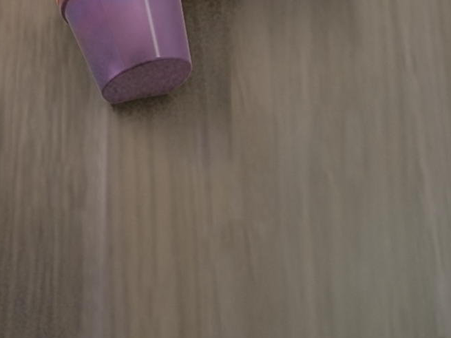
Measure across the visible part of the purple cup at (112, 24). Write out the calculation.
Physical size ≈ 5.1 cm
Edge pixels: (73, 34), (181, 7)
Apparent size = sqrt((181 - 73)^2 + (34 - 7)^2) = 111 px
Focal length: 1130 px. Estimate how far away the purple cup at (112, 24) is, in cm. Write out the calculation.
Depth = focal length * physical size / apparent size = 1130 * 5.1 / 111 = 51.9 cm
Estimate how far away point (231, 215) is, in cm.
50.3
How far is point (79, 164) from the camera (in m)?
0.510
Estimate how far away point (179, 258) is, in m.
0.491
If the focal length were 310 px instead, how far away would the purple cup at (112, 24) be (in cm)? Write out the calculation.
Depth = focal length * physical size / apparent size = 310 * 5.1 / 111 = 14.2 cm
